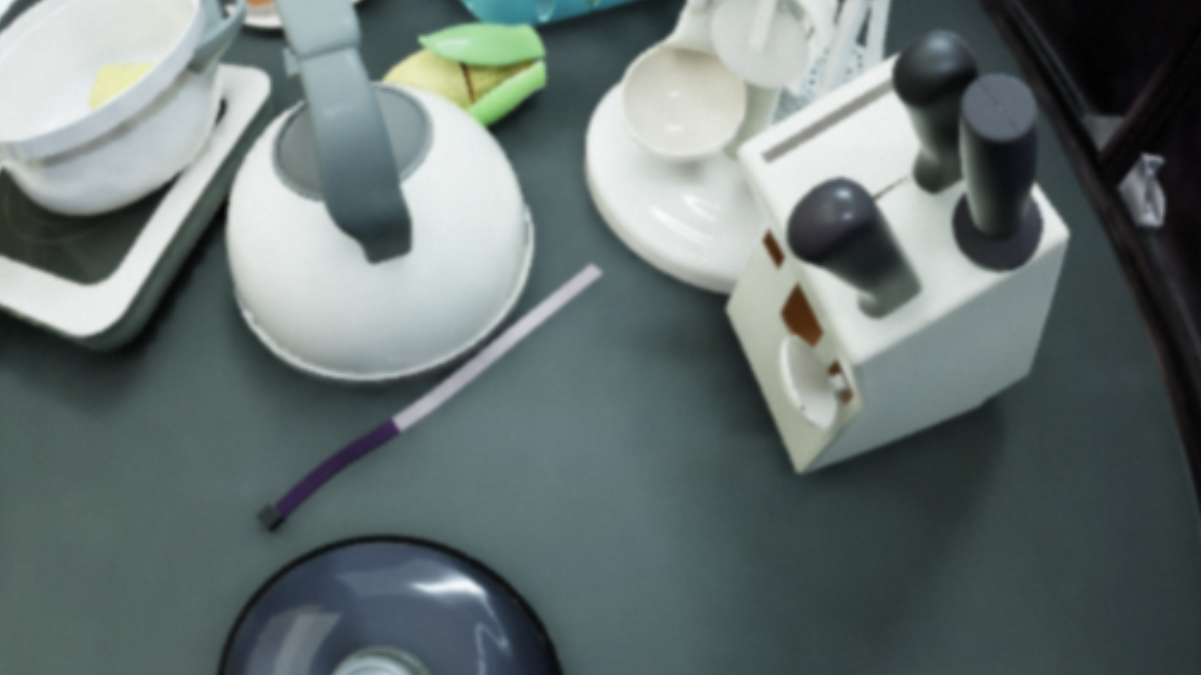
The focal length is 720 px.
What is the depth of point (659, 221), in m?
0.29
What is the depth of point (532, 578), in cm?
22.7
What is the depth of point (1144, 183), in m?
0.28
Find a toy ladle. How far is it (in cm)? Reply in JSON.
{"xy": [692, 108], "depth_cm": 29.2}
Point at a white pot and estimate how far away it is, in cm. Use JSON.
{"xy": [15, 80], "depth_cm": 27.0}
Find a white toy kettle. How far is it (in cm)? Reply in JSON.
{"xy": [441, 240], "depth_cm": 23.7}
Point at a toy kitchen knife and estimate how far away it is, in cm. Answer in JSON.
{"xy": [943, 63], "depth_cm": 11.2}
